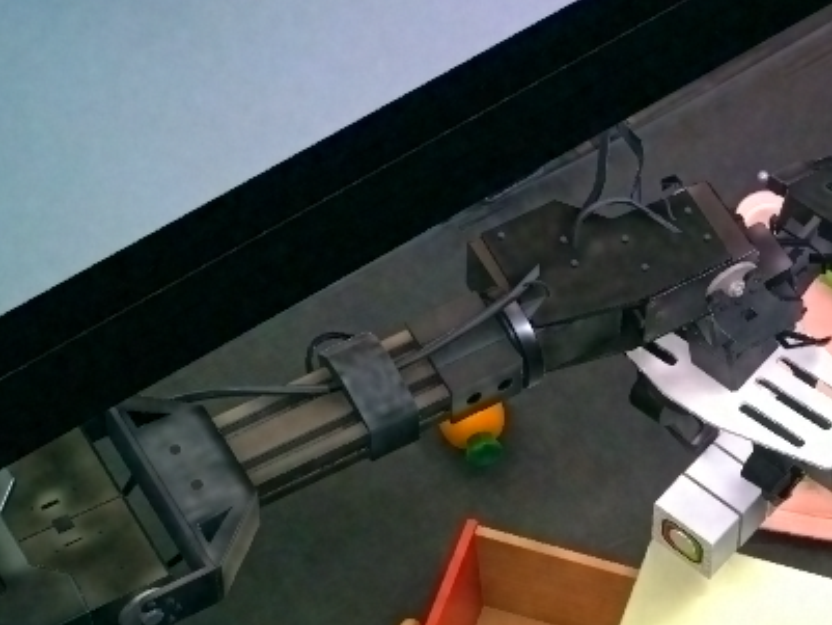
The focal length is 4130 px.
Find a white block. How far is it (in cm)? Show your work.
Position in the image: (712, 459)
Opposite edges: (701, 453), (757, 529)
Span in the image = √((757 − 701)² + (529 − 453)²) = 94 px
Actual span ≈ 4.9 cm
Distance from the camera = focal length × actual span ÷ span in the image = 4130 × 4.9 ÷ 94 = 215.3 cm
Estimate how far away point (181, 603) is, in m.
1.724
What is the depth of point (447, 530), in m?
2.257
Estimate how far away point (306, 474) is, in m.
1.770
